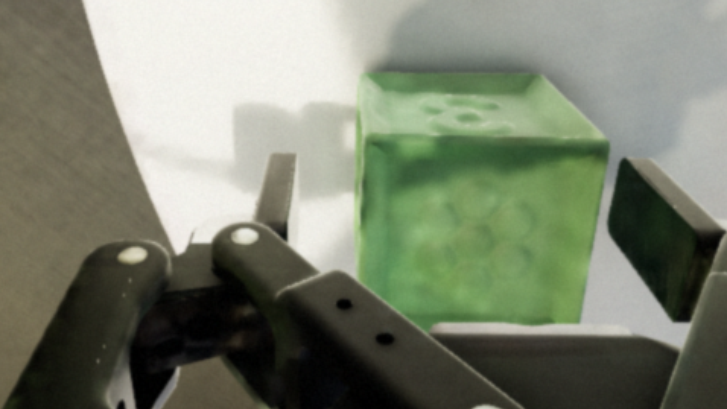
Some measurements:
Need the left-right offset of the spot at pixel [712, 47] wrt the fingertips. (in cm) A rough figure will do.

Right by 8 cm.

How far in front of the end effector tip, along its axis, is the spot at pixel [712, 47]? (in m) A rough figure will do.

0.03 m.

